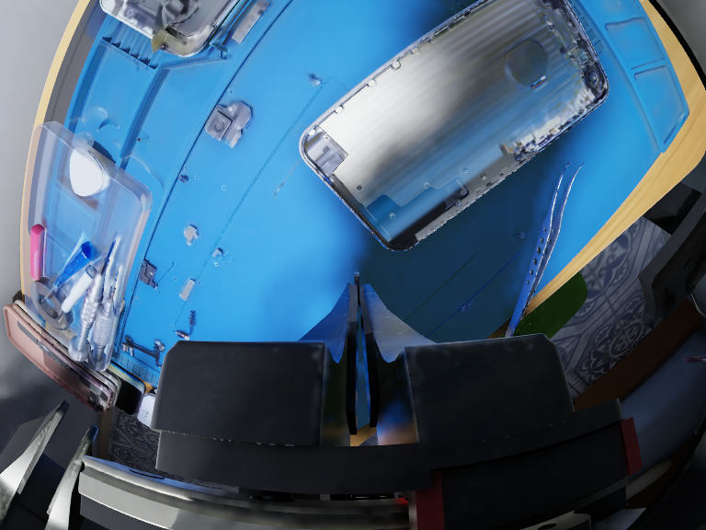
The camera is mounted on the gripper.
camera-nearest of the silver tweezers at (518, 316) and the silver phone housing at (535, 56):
the silver phone housing
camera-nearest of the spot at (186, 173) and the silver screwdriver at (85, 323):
the spot at (186, 173)
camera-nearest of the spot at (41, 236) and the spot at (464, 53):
the spot at (464, 53)
